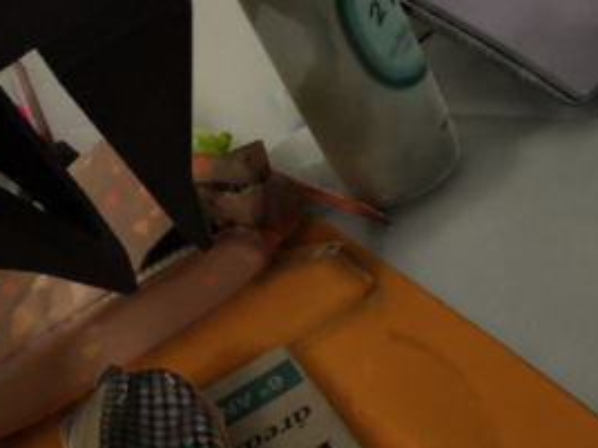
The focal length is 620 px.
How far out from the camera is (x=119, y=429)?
0.592 ft

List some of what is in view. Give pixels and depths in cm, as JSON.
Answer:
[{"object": "green plastic bottle", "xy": [380, 141], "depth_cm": 29.2}]

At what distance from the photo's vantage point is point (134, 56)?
75mm

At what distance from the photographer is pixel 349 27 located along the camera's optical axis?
26.5 cm

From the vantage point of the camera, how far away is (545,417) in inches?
6.94

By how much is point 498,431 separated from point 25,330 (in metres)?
0.210

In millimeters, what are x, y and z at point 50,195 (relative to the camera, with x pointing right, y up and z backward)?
(-54, 7, -128)

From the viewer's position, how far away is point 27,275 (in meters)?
0.281

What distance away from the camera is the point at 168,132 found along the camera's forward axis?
93 millimetres

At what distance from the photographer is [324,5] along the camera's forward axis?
10.15 inches

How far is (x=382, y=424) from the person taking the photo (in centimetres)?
20.3

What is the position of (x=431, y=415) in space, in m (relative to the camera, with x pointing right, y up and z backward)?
(0.045, -0.062, -0.197)
